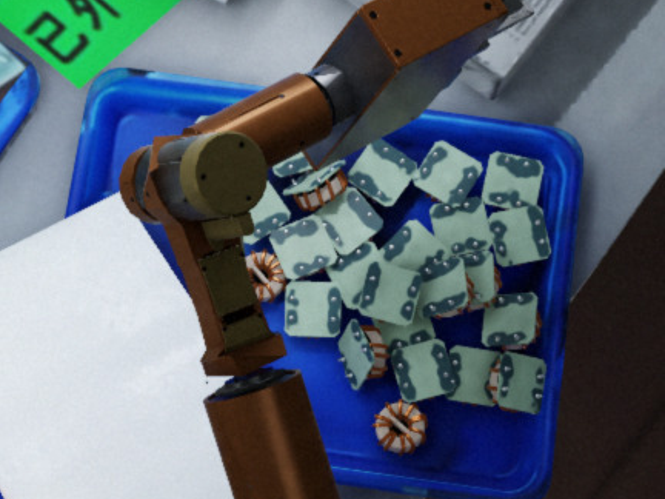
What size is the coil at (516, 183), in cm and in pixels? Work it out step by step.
Real size ~ 3.7 cm
Edge pixels: (485, 177), (540, 188)
Apparent size = sqrt((540 - 485)**2 + (188 - 177)**2) = 56 px
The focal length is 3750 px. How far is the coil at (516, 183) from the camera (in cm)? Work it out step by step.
Depth = focal length * real size / apparent size = 3750 * 3.7 / 56 = 247.8 cm
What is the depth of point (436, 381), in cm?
241.6
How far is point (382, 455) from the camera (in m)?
2.418
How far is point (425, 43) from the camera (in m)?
2.174
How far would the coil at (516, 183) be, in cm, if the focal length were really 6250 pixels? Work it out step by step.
Depth = focal length * real size / apparent size = 6250 * 3.7 / 56 = 412.9 cm
